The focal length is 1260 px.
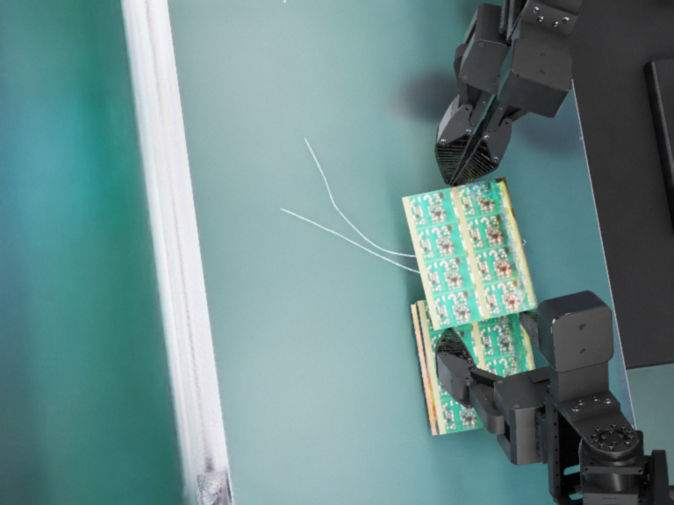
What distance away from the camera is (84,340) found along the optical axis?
3.744 feet

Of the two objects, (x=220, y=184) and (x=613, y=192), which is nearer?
(x=220, y=184)

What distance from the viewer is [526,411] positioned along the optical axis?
962 millimetres

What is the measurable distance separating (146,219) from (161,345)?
0.12 meters

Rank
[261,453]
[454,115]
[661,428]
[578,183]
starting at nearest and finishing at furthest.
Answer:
[454,115] → [261,453] → [578,183] → [661,428]

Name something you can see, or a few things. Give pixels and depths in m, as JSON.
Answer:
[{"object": "circuit panel", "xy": [466, 282], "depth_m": 1.117}]

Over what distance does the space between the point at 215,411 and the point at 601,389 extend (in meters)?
0.38

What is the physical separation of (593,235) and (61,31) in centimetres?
54.4

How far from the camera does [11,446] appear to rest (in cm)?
111.7

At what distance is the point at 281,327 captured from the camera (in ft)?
3.83

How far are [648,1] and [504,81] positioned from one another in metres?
0.94

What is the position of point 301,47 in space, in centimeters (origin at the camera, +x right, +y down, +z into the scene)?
(-3.4, -19.8, 121.8)

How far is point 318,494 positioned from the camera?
114.7cm

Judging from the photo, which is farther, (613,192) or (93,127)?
(613,192)

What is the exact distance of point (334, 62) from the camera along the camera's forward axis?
1.22m

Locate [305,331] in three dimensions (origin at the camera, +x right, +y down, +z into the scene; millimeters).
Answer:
(-29, 74, 1171)

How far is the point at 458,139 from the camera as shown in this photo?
1.09 meters

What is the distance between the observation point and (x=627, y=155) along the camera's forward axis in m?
1.73
